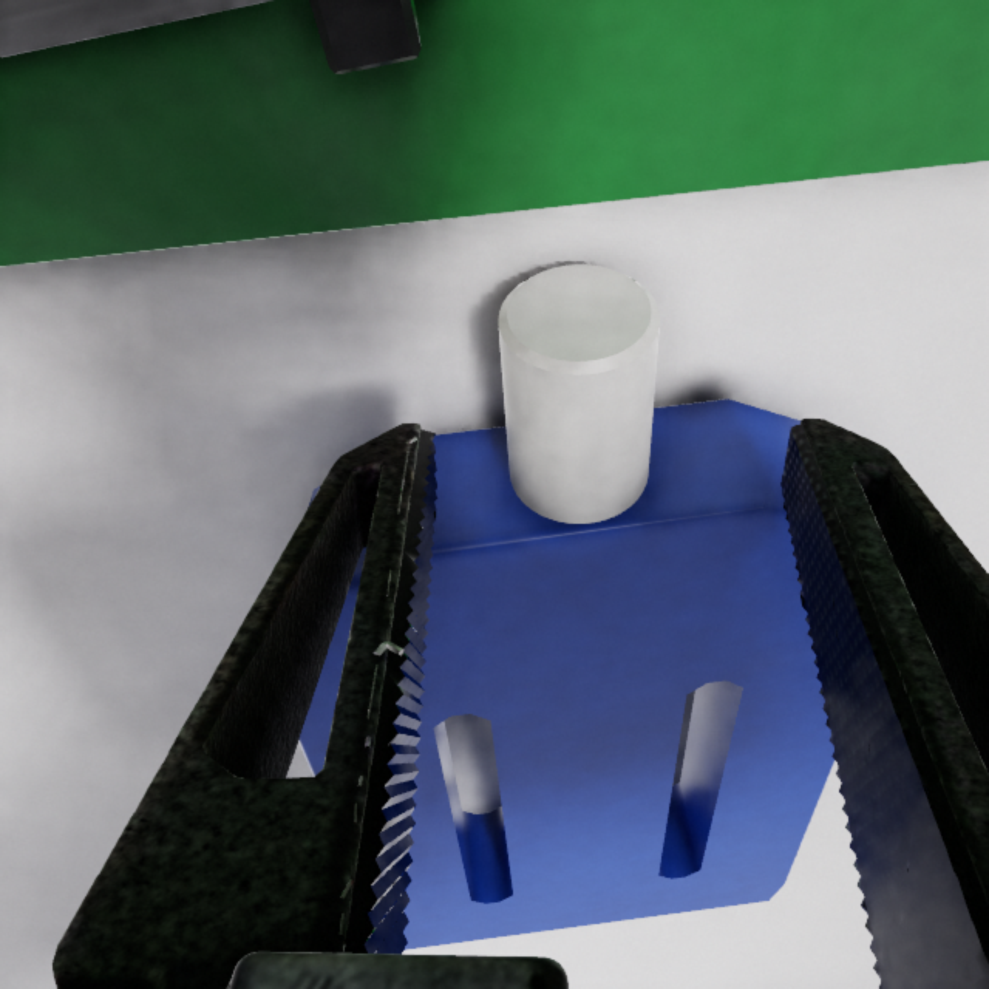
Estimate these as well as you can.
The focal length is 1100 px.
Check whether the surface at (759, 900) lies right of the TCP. yes
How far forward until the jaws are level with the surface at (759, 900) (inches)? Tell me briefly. About 1.5 inches, forward only.
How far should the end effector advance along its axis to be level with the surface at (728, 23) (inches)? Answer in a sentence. I'd say 0.5 inches.
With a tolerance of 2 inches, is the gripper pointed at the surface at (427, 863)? no
